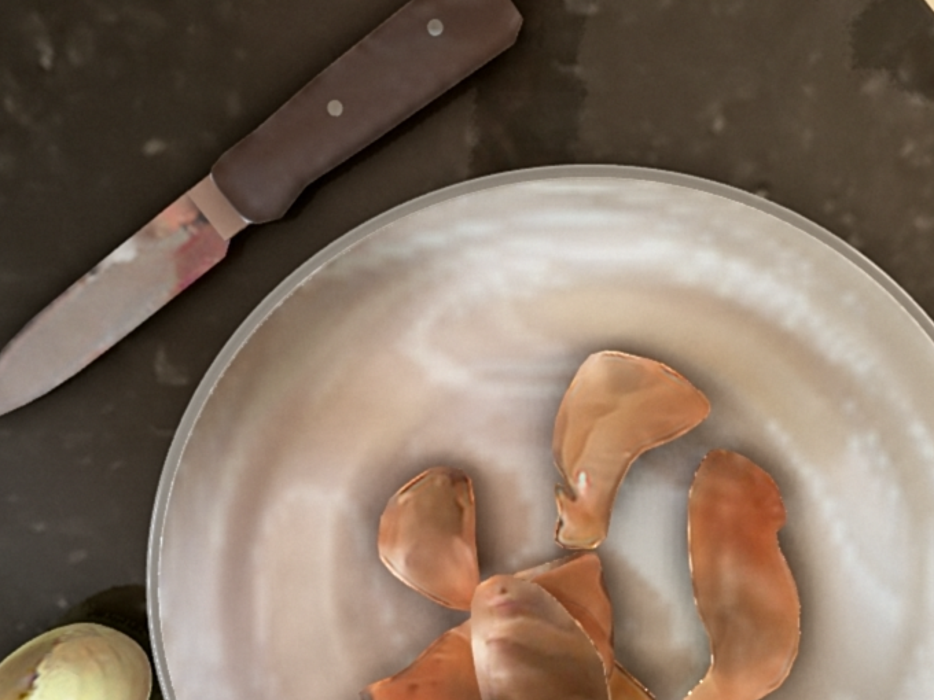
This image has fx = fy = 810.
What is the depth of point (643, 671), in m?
0.239
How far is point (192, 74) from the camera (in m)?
0.216
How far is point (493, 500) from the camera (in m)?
0.230
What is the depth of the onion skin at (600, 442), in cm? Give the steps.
Actual size ~ 4.4 cm
Edges: (556, 496), (664, 366)
Size in pixels = sqrt((664 - 556)**2 + (496 - 366)**2) = 169 px
Depth = focal length * actual size / size in pixels = 810 * 4.4 / 169 = 21.1 cm
